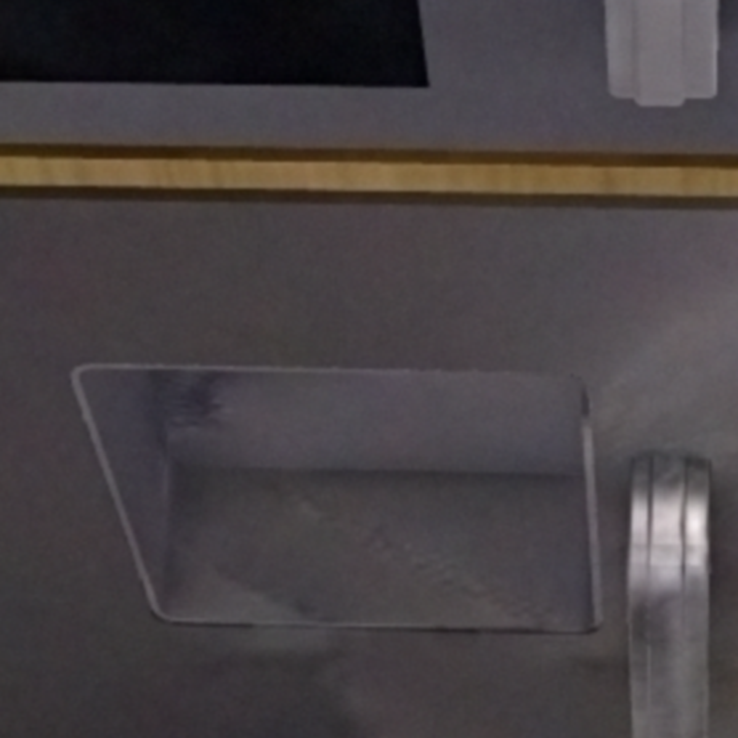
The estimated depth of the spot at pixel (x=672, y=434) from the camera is 32.9 inches.
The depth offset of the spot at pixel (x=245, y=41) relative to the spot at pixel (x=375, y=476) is -11.6 inches.
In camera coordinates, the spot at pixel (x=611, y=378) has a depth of 31.9 inches.
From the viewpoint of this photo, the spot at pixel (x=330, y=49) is 26.9 inches away.
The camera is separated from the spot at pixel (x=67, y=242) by 30.2 inches.
